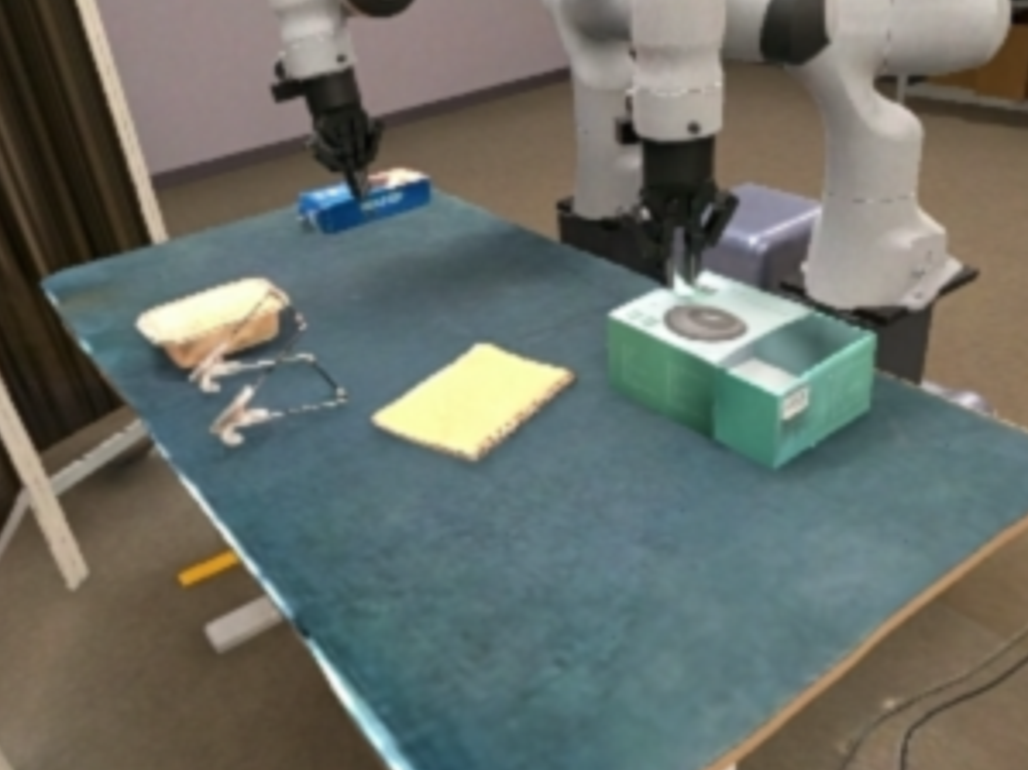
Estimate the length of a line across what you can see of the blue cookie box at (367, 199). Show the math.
True size ≈ 24.9 cm
Endpoints: (296, 219), (429, 183)
Size in pixels = √((429 - 296)² + (219 - 183)²) = 138 px
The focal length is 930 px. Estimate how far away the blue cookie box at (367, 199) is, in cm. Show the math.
Depth = focal length · true size / size in pixels = 930 · 24.9 / 138 = 167.8 cm
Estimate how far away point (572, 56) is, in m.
1.472
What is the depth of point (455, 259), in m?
1.481
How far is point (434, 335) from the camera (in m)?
1.258
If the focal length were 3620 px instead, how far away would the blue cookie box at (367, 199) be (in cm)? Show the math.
Depth = focal length · true size / size in pixels = 3620 · 24.9 / 138 = 653.2 cm
